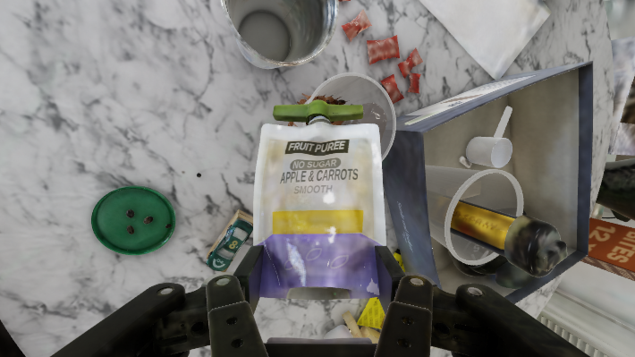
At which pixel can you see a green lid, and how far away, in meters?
(137, 197), 0.325 meters

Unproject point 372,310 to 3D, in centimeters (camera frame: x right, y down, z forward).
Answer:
(9.6, 23.1, 47.3)

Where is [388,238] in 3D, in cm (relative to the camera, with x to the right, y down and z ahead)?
(12.0, 10.1, 45.9)

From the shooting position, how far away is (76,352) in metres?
0.068

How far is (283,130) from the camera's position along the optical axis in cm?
18.3

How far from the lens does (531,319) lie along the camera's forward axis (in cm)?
8.0

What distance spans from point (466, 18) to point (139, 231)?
54.3 centimetres

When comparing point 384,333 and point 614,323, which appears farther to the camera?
point 614,323

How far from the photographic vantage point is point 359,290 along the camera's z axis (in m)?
0.131

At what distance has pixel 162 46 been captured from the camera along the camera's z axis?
305 mm

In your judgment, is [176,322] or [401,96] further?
[401,96]

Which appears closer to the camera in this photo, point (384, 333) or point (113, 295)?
point (384, 333)

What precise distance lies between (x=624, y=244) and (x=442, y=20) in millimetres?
698

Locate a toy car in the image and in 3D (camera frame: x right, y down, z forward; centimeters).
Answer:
(243, 232), at (-9.0, 6.6, 33.2)

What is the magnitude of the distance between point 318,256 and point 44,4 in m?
0.363

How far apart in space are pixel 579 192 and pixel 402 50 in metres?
0.351

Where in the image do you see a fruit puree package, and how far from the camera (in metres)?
[344,211], 0.140 metres

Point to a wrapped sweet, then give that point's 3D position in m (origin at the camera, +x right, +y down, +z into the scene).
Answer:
(390, 80), at (0.104, -0.139, 0.393)

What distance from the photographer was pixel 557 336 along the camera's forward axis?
0.073 meters

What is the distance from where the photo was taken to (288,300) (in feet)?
1.386

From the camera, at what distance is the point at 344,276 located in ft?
0.413
